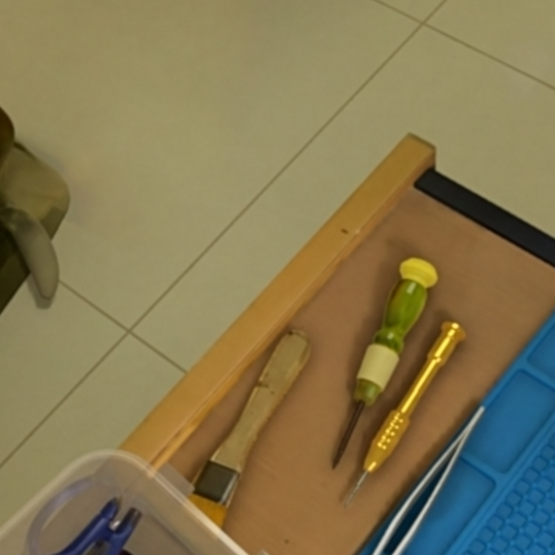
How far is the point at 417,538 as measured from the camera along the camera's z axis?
65.1 centimetres

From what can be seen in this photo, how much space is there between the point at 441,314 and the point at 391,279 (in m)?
0.035

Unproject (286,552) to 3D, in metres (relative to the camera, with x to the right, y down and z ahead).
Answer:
(0.004, 0.134, 0.653)

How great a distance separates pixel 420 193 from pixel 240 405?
0.167m

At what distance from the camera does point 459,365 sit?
70.0 centimetres

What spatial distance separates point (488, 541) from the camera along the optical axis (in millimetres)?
648

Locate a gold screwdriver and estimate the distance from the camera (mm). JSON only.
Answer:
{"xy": [450, 337], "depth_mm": 697}

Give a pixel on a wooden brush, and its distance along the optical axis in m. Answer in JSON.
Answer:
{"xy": [206, 497], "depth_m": 0.664}

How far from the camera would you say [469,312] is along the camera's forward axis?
0.716 m

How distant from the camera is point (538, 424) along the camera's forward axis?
26.70 inches

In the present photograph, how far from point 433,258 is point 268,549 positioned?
18.9 centimetres

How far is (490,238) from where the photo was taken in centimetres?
74.1

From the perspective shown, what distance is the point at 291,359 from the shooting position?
703 millimetres

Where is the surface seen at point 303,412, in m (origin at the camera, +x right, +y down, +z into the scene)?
(0.013, 0.070, 0.692)

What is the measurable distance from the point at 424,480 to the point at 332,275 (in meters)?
0.135

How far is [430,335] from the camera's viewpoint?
2.333 ft

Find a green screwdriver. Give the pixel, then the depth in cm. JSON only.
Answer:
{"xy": [379, 367], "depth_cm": 68.7}
